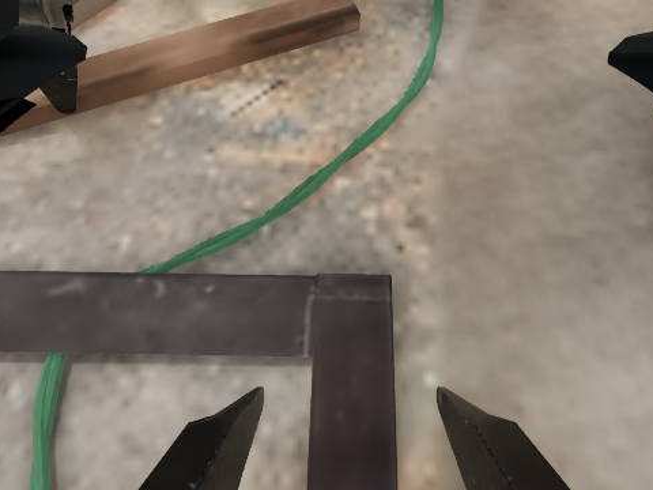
In the real scene, the green cord at pixel (226, 238) and the dark grey try square at pixel (358, 358) are separated by 85 millimetres, point to point.
With the dark grey try square at pixel (358, 358) set to zero depth, the green cord at pixel (226, 238) sits at 29 millimetres.
Out of point (230, 67) and point (191, 278), closest to the camera is point (191, 278).
Looking at point (399, 110) and point (332, 453), what sits nearer the lens is point (332, 453).
